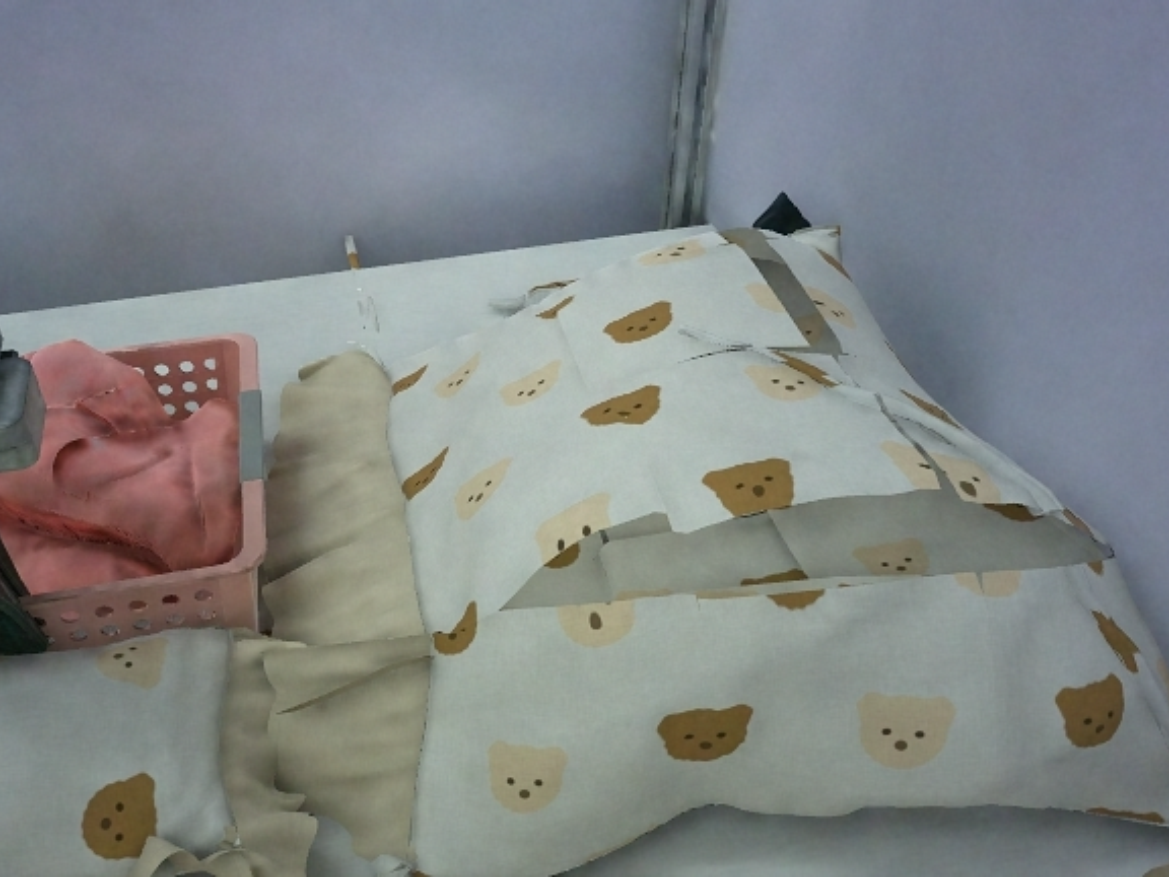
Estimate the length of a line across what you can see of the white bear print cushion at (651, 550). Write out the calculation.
True size ≈ 43.7 cm
Edge pixels: (259, 574), (1090, 525)
Size in the image = √((1090 − 259)² + (574 − 525)²) = 832 px
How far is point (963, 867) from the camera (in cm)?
45.3
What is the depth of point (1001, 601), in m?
0.42
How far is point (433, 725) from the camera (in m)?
0.47
